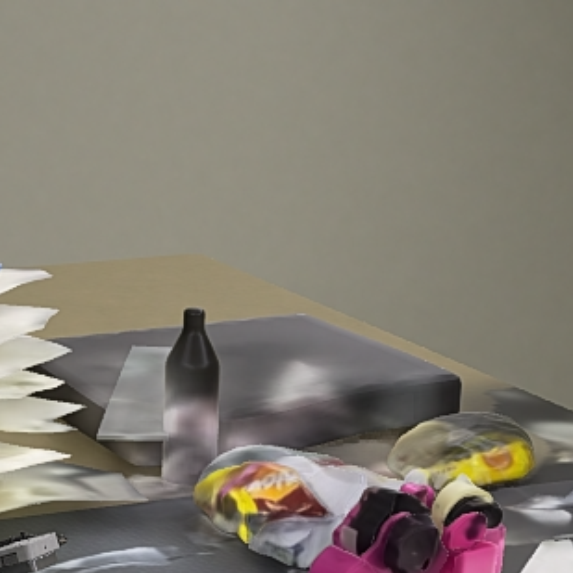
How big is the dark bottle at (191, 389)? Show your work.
Real size ≈ 21.4 cm
Edges: (188, 485), (194, 308)
Apparent size = √((194 - 188)² + (485 - 308)²) = 177 px
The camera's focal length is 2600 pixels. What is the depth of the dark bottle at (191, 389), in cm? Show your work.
Distance = focal length · real size / apparent size = 2600 · 21.4 / 177 = 314.4 cm
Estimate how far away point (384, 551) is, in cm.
264.8
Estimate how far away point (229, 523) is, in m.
2.91
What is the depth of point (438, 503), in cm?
273.3
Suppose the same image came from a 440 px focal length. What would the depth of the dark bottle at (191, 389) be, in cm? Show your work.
Distance = focal length · real size / apparent size = 440 · 21.4 / 177 = 53.2 cm
